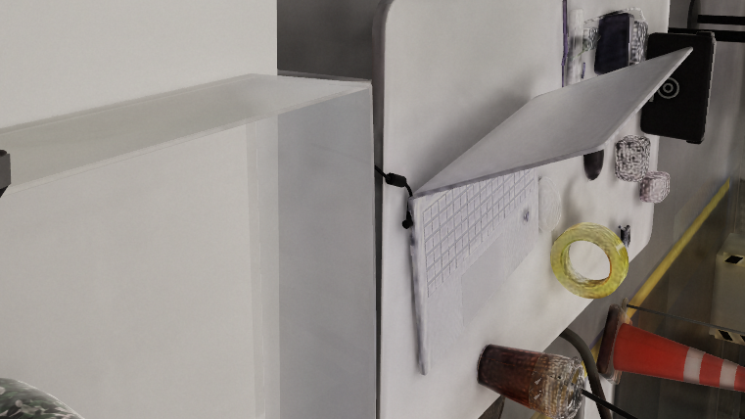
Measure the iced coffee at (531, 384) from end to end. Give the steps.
True span ≈ 13.9 cm
Opposite edges: (476, 376), (581, 392)
Apparent span = √((581 − 476)² + (392 − 376)²) = 106 px
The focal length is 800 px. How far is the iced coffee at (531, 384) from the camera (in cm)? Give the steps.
Distance = focal length × true span ÷ apparent span = 800 × 13.9 ÷ 106 = 104.9 cm
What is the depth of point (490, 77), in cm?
103.8
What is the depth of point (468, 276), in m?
1.01
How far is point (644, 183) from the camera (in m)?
1.75
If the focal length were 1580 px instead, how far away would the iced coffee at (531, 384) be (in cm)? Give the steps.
Distance = focal length × true span ÷ apparent span = 1580 × 13.9 ÷ 106 = 207.2 cm
